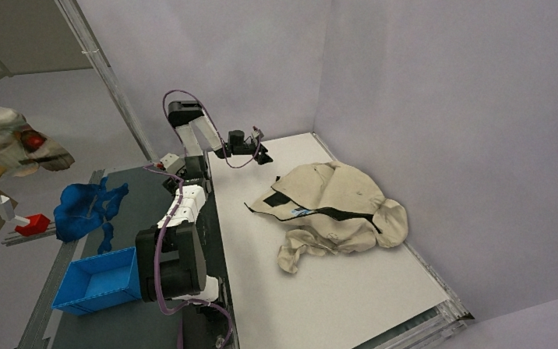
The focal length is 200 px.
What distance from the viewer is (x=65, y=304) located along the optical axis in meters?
0.577

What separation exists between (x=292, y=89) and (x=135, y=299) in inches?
47.31

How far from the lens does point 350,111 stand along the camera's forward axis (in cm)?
103.0

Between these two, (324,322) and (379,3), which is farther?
(379,3)

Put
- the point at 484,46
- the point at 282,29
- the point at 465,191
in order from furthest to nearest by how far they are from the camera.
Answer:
the point at 282,29 → the point at 465,191 → the point at 484,46

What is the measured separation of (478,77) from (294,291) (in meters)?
0.817

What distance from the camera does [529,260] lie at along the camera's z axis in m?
0.503

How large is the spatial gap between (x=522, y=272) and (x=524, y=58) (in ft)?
1.693

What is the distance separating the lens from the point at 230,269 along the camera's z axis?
75.8 cm

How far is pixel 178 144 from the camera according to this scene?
1204mm

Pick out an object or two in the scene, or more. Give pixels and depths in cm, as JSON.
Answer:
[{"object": "blue bin", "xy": [82, 293], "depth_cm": 67.6}, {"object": "beige jacket", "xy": [340, 216], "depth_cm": 92.9}, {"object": "crumpled blue cloth", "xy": [74, 210], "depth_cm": 88.2}]

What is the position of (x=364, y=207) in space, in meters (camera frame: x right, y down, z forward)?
(0.383, 0.148, 0.910)

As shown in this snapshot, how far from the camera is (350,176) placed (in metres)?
0.979

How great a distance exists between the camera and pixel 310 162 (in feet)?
3.958

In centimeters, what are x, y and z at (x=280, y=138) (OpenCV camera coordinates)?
(1.5, -24.7, 138.6)

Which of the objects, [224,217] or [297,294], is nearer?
[297,294]

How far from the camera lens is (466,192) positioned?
0.605 meters

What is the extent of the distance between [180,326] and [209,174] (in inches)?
27.49
